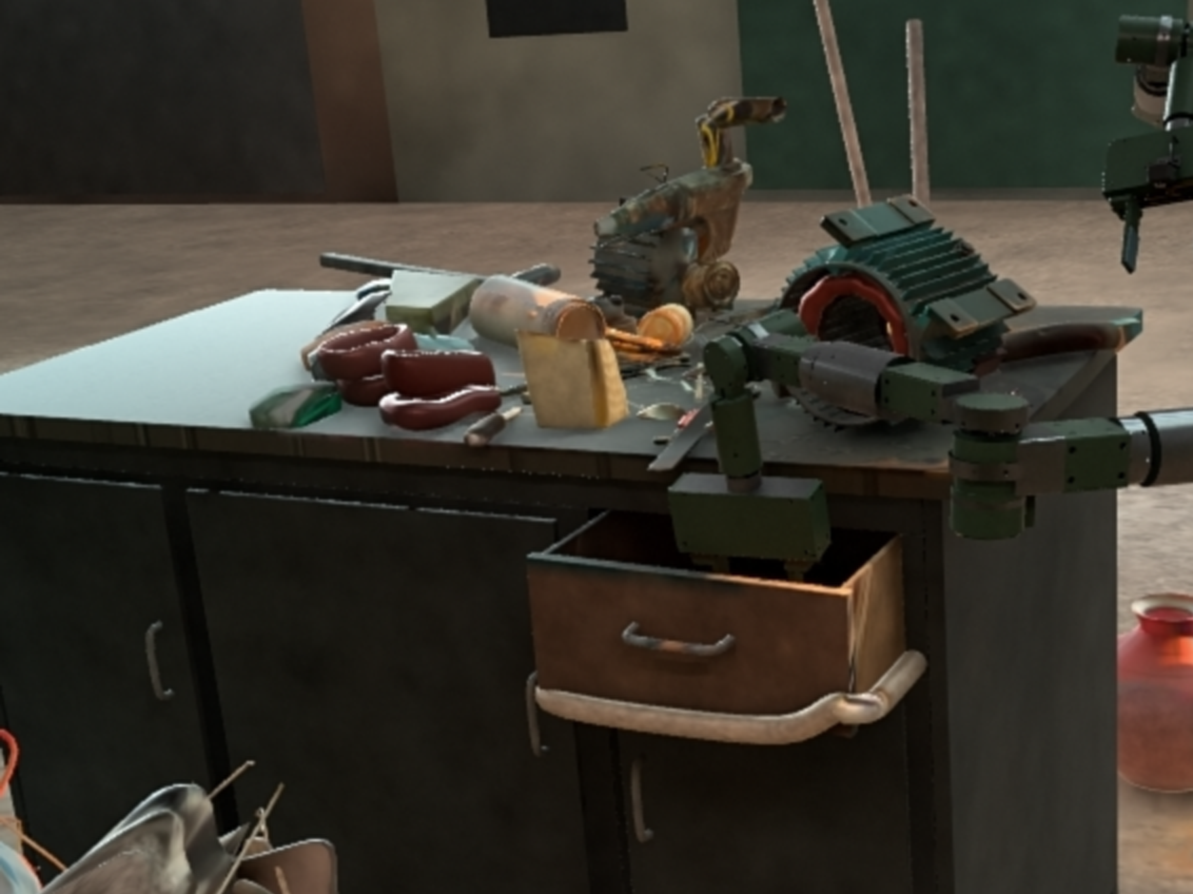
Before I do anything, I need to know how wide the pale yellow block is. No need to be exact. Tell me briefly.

roughly 11 cm

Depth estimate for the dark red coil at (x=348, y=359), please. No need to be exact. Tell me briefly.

Roughly 227 cm.

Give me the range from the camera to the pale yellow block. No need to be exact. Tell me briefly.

It's roughly 211 cm from the lens.

